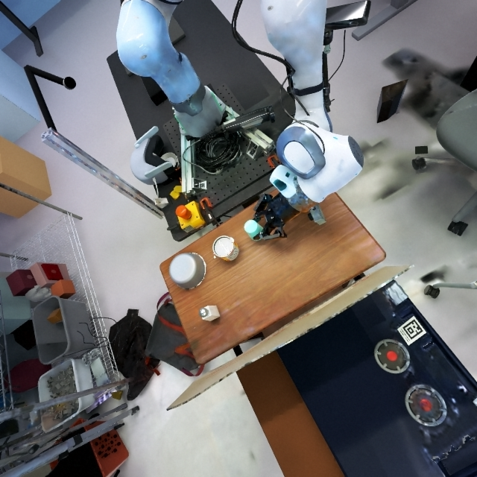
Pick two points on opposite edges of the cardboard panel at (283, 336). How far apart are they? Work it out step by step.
Actual size ≈ 61.5 cm
Endpoints: (166, 408), (398, 266)
Size in the image = √((398 − 166)² + (408 − 266)²) = 272 px
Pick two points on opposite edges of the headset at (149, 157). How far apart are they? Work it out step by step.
Actual size ≈ 19.7 cm
Endpoints: (138, 140), (167, 184)
Size in the image = √((167 − 138)² + (184 − 140)²) = 53 px
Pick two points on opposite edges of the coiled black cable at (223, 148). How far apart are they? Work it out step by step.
Actual size ≈ 16.0 cm
Endpoints: (196, 161), (239, 142)
Size in the image = √((239 − 196)² + (161 − 142)²) = 47 px
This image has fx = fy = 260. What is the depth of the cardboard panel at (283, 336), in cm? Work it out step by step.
Distance from the camera = focal length × actual size / size in the image = 260 × 61.5 / 272 = 58.8 cm
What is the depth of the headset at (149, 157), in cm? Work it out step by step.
Distance from the camera = focal length × actual size / size in the image = 260 × 19.7 / 53 = 96.6 cm
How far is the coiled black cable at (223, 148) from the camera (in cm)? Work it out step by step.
Distance from the camera = focal length × actual size / size in the image = 260 × 16.0 / 47 = 88.5 cm
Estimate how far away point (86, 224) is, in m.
2.108
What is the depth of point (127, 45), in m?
0.570
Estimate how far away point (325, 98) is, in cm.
80.7
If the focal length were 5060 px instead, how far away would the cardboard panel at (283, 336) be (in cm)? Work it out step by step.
Distance from the camera = focal length × actual size / size in the image = 5060 × 61.5 / 272 = 1144.1 cm
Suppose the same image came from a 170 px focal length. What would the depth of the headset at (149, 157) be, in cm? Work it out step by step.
Distance from the camera = focal length × actual size / size in the image = 170 × 19.7 / 53 = 63.2 cm
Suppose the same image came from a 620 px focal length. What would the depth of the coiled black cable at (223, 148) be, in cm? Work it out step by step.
Distance from the camera = focal length × actual size / size in the image = 620 × 16.0 / 47 = 211.1 cm
